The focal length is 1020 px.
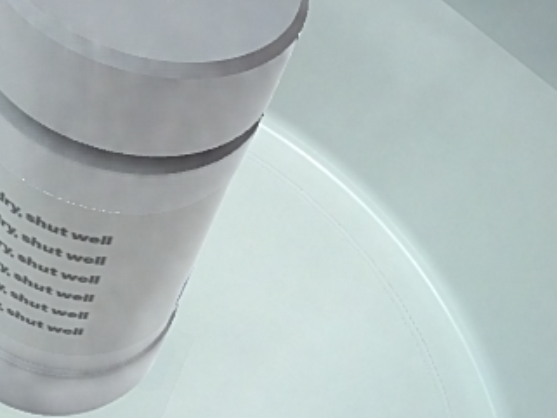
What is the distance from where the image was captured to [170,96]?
89mm

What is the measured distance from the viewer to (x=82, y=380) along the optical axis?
125 millimetres

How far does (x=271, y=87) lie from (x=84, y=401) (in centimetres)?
5.4

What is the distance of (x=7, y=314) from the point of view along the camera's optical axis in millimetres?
116

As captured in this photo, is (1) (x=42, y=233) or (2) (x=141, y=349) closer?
(1) (x=42, y=233)

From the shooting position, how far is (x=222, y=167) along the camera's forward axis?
0.103 metres

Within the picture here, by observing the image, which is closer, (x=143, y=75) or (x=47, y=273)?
(x=143, y=75)

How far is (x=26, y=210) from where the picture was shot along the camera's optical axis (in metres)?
0.102

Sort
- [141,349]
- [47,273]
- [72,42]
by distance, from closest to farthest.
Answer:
[72,42] → [47,273] → [141,349]

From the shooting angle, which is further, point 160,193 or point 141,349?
point 141,349

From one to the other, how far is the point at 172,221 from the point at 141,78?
0.022 metres

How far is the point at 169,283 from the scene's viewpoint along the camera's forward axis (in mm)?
117

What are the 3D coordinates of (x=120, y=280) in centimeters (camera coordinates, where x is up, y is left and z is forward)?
(-0.8, 1.7, 11.0)

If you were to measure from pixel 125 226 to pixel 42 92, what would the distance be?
0.060 ft

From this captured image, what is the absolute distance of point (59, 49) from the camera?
8.6 centimetres

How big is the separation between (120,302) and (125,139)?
2.8 cm

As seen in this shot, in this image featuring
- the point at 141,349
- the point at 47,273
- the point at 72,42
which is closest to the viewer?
the point at 72,42

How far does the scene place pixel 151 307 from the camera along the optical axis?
0.119 meters

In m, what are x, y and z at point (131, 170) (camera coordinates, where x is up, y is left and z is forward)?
(0.004, 0.014, 0.096)

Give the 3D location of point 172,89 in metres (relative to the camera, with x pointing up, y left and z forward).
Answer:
(0.010, 0.009, 0.088)

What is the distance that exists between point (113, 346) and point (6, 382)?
0.053ft

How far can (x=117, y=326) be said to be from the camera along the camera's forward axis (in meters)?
0.118
